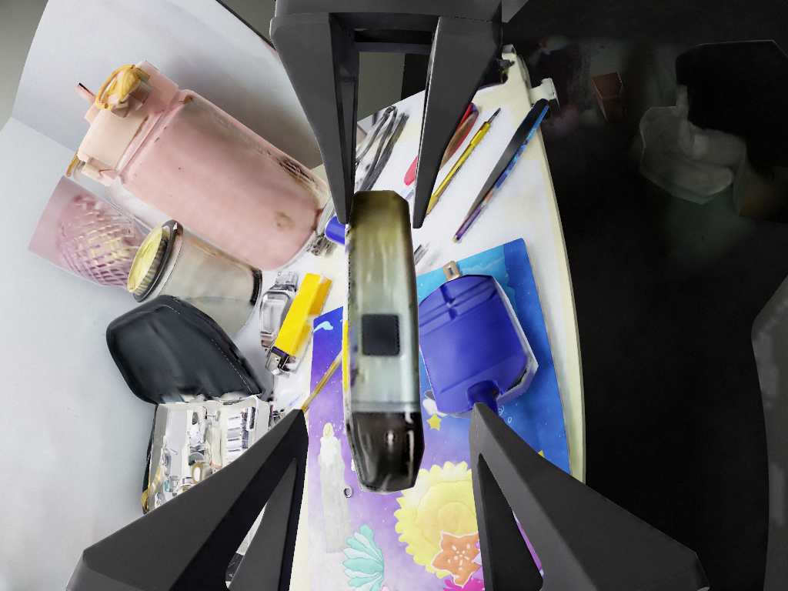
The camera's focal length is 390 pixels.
Query: Please tell me the depth of the orange lighter as seen from the camera.
Result: About 10.5 in from the camera.
Query: Distance from the pink water bottle @ (267, 207) to the pink textured plastic container @ (100, 235)?
Result: About 6.4 in, straight-line.
Query: Please check if the green vape pen @ (375, 270)'s width goes beyond 0.5 in.
Result: Yes.
Query: Compare the depth of the green vape pen @ (375, 270) and the blue container @ (462, 352); which is closer to the camera?
Result: The green vape pen is in front.
